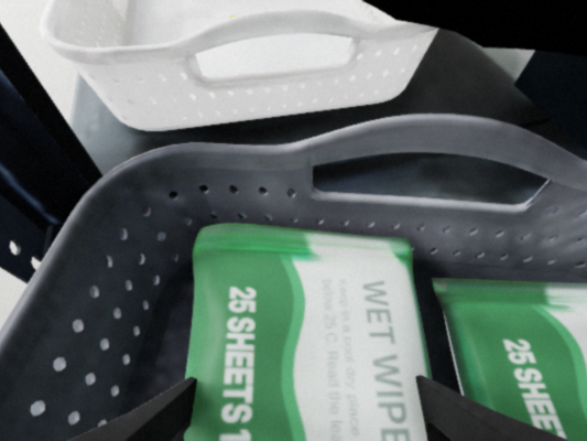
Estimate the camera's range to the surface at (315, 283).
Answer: 12.0 cm
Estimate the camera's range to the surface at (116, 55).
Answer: 17.2 cm
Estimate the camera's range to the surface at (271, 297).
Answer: 11.5 cm
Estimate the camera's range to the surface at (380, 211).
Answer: 14.7 cm
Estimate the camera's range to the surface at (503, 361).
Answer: 12.7 cm
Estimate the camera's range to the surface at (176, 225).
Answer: 15.0 cm
